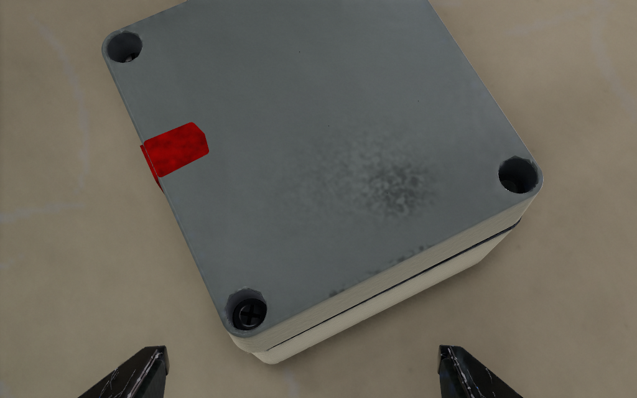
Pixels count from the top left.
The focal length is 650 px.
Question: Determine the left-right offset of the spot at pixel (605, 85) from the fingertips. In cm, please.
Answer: right by 9.6

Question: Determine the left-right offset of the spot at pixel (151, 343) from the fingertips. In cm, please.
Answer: left by 4.5

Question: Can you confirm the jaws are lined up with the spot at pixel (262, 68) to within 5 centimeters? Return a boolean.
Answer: true

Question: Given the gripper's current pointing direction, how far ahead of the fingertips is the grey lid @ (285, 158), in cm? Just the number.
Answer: 4.3

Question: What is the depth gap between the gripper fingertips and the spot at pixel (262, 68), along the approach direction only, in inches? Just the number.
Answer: 2.4

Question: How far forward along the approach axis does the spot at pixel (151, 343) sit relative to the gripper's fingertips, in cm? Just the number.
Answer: 5.3

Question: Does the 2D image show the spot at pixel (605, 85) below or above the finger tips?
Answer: above

